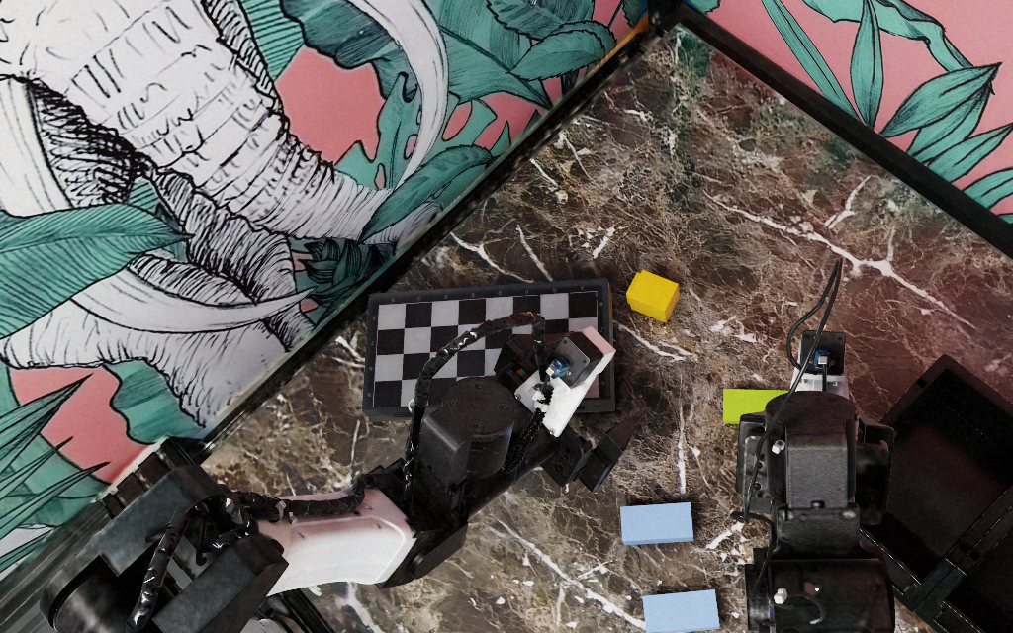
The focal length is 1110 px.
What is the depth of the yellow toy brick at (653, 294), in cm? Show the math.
True size ≈ 5.1 cm
Edges: (629, 285), (675, 304)
Size in the image = sqrt((675 - 629)^2 + (304 - 285)^2) = 50 px
Depth = focal length * true size / size in the image = 1110 * 5.1 / 50 = 113.2 cm
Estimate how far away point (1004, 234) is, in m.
1.080
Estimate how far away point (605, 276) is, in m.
1.123
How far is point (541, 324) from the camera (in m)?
0.807
